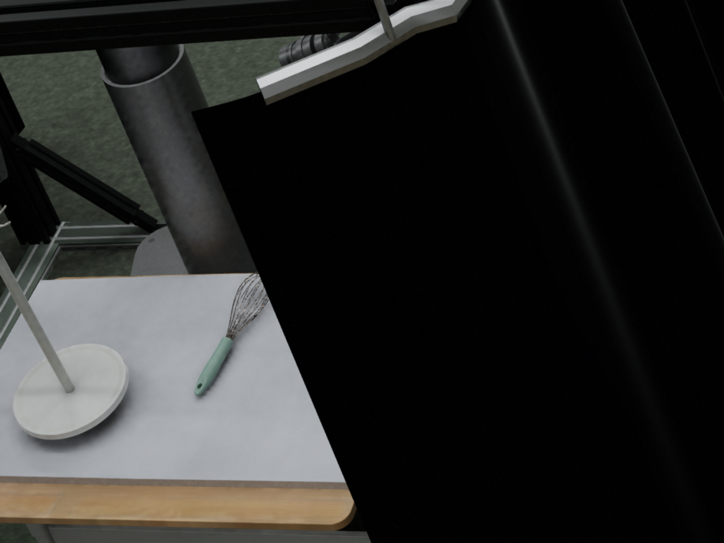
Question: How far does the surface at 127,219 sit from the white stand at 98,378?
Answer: 1.45 m

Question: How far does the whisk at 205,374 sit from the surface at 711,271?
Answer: 1.80 m

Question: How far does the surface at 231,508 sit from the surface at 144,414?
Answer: 0.30 m

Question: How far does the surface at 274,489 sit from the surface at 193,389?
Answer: 0.30 m

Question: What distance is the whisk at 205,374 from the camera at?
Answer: 3.91 m

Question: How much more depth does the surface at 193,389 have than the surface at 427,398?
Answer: 1.88 m

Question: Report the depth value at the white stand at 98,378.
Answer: 3.94 m

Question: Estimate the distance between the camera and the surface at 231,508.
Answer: 3.70 m

